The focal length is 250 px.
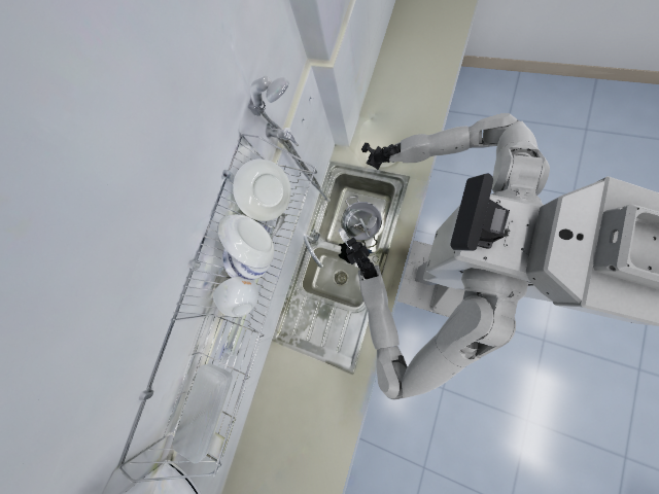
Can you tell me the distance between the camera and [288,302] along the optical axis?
1527 millimetres

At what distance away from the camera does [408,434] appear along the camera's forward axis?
200.8cm

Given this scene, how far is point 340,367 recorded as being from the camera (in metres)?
1.401

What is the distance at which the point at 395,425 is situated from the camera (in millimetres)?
2036

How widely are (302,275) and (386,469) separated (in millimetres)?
1752

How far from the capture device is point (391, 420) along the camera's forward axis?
2.048m

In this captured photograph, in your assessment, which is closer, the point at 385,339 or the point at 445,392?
the point at 385,339

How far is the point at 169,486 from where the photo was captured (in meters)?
0.852

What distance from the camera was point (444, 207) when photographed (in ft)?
7.412

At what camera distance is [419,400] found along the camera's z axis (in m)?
2.034

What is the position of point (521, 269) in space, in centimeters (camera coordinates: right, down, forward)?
(44.9, 5.2, 59.4)

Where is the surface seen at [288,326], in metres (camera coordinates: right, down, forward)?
(-0.241, 0.473, 1.505)

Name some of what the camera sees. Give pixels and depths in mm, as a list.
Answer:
- white deep plate (239, 239): 729 mm
- wire dish rack (147, 395): 709 mm
- white bowl (240, 296): 768 mm
- steel pot (348, 216): 1751 mm
- white tray (208, 407): 795 mm

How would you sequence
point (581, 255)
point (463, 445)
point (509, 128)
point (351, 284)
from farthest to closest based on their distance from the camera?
point (463, 445)
point (351, 284)
point (509, 128)
point (581, 255)

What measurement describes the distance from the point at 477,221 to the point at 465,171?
6.763 feet

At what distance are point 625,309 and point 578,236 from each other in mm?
300

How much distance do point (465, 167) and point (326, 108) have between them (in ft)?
5.153

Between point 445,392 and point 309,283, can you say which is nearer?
point 309,283
